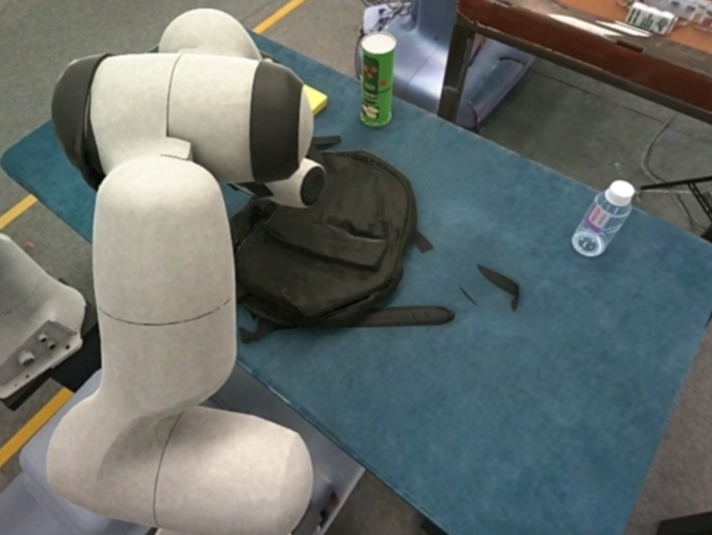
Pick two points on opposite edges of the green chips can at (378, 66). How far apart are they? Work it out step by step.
Physical size ≈ 20.3 cm
Endpoints: (378, 32), (378, 123)
Size in pixels = 123 - 32 = 91 px
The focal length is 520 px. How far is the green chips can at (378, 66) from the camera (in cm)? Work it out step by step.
Depth = focal length × physical size / size in pixels = 520 × 20.3 / 91 = 116.0 cm
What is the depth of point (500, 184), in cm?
109.0
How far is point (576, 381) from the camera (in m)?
0.86
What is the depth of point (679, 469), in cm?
145.8
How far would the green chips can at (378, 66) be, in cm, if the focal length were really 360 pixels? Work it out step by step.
Depth = focal length × physical size / size in pixels = 360 × 20.3 / 91 = 80.3 cm
